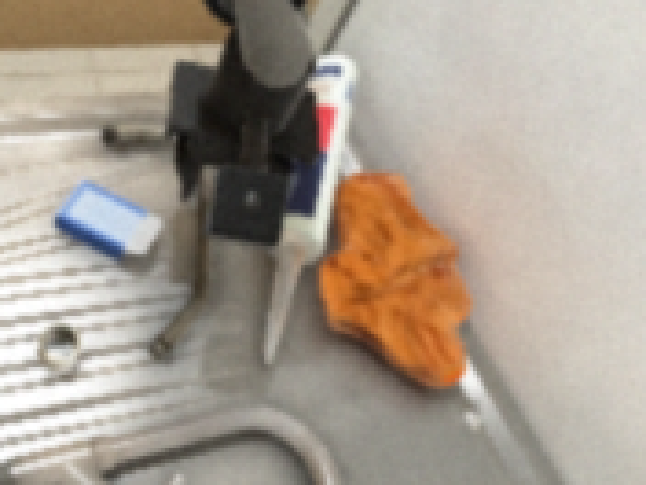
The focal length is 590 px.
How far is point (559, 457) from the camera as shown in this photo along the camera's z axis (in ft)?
1.660

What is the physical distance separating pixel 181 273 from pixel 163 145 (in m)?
0.139

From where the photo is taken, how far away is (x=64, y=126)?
0.483 metres

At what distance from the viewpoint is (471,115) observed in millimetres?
533

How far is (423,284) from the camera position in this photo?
1.648ft

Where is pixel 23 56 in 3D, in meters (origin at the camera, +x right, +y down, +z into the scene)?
(-0.925, -0.576, 1.631)

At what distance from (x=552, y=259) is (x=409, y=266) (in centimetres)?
9.4

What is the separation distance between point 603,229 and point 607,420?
13.0 cm

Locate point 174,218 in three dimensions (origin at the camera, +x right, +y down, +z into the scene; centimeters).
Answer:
(-13.2, -2.0, 48.3)

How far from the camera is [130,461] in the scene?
0.356 metres

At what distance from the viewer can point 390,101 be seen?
60.4 centimetres

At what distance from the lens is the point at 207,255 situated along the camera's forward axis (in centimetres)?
45.9

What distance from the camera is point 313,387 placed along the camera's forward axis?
0.449 metres

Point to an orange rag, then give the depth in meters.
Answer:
(390, 288), 0.496 meters
